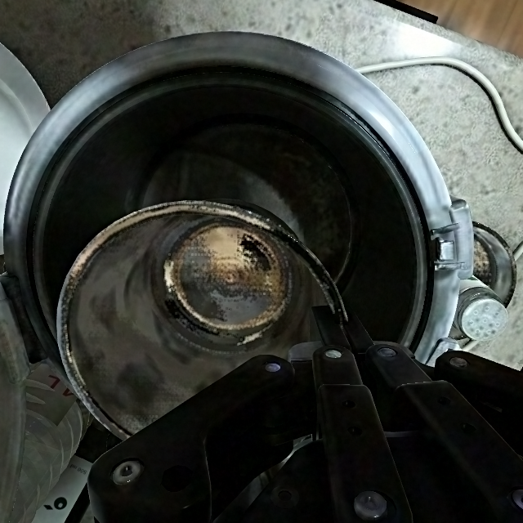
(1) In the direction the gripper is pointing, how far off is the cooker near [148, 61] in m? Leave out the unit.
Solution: 0.092
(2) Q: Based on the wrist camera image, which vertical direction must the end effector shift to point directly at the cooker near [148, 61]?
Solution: up
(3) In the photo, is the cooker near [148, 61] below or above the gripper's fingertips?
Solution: above
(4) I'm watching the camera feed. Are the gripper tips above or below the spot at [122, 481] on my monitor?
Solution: above
